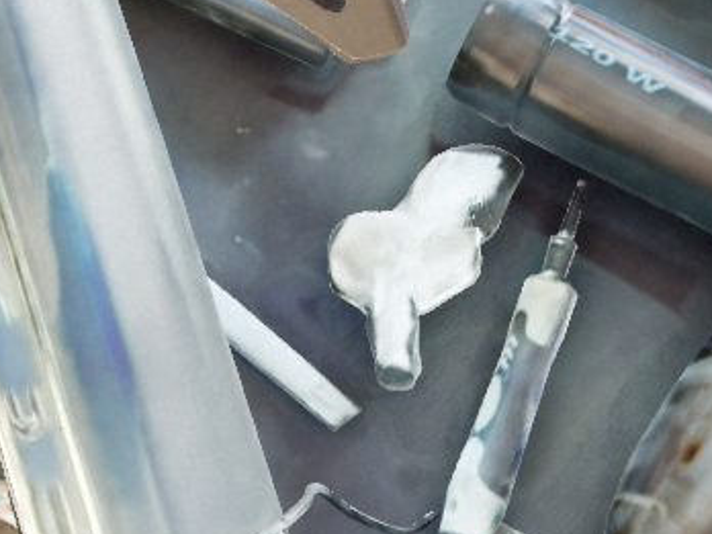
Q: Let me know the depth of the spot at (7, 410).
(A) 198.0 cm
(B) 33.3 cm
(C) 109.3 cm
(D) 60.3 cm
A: D
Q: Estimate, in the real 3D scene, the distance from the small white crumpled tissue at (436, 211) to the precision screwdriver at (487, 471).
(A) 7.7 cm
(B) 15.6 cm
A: A
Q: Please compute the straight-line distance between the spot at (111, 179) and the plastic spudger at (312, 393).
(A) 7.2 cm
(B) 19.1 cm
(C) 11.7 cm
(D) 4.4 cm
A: B
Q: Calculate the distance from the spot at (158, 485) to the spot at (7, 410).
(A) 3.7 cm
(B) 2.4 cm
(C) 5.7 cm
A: A
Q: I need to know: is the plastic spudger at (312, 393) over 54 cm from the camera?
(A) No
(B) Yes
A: B
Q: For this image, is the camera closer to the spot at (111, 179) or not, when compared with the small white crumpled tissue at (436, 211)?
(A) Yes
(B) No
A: A
